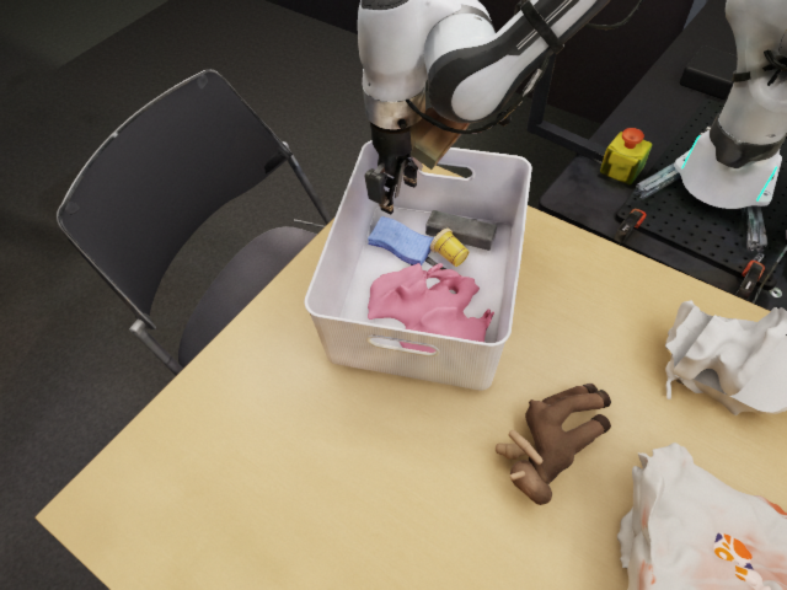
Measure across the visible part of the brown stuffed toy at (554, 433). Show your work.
True size ≈ 9.2 cm
Edge pixels: (526, 410), (577, 453)
Apparent size = √((577 - 526)² + (453 - 410)²) = 67 px
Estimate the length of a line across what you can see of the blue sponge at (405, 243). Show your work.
True size ≈ 11.3 cm
Edge pixels: (373, 229), (429, 254)
Apparent size = √((429 - 373)² + (254 - 229)²) = 61 px
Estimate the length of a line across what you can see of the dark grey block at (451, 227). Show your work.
True size ≈ 12.8 cm
Edge pixels: (426, 221), (494, 238)
Apparent size = √((494 - 426)² + (238 - 221)²) = 70 px
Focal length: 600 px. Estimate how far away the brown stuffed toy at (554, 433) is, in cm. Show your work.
Distance = focal length × true size / apparent size = 600 × 9.2 / 67 = 82.4 cm
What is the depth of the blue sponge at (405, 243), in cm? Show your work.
Distance = focal length × true size / apparent size = 600 × 11.3 / 61 = 111.1 cm
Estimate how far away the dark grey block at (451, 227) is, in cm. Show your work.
Distance = focal length × true size / apparent size = 600 × 12.8 / 70 = 109.7 cm
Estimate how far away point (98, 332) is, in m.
2.213
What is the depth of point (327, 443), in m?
0.893
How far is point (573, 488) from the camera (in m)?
0.843
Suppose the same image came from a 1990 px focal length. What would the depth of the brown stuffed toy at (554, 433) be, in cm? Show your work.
Distance = focal length × true size / apparent size = 1990 × 9.2 / 67 = 273.3 cm
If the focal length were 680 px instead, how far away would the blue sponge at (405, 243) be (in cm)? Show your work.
Distance = focal length × true size / apparent size = 680 × 11.3 / 61 = 126.0 cm
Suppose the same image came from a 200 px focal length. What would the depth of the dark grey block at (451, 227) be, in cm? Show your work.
Distance = focal length × true size / apparent size = 200 × 12.8 / 70 = 36.6 cm
